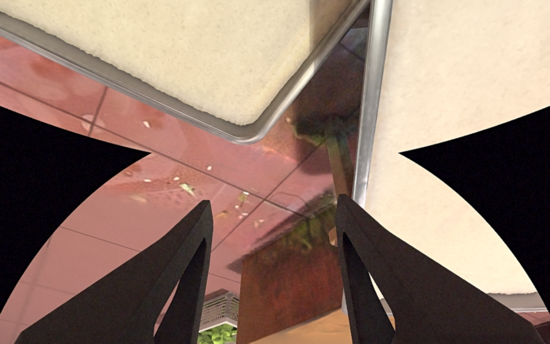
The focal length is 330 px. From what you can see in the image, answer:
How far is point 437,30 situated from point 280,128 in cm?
44.4

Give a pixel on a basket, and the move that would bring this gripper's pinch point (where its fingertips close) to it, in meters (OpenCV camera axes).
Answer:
(212, 323), offset (-0.201, 0.472, 0.935)

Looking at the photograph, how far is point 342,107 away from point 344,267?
0.54 m

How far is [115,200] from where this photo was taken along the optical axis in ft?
2.68

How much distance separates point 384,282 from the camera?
0.265ft

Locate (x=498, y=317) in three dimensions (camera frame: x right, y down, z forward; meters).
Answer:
(0.041, 0.027, 0.061)

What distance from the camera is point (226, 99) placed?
435 mm

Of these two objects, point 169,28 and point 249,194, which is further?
point 249,194

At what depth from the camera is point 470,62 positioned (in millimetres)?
247

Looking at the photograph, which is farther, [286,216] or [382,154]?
[286,216]

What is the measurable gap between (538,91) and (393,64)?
0.12m

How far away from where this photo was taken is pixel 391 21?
227mm

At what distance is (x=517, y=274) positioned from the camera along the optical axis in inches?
18.42

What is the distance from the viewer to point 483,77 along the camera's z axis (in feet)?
0.84

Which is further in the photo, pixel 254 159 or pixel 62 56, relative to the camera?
pixel 254 159

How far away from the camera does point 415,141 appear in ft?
0.98

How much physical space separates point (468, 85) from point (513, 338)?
0.826 ft

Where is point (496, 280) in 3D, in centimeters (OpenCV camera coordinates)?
(32.1, 15.8, 48.3)
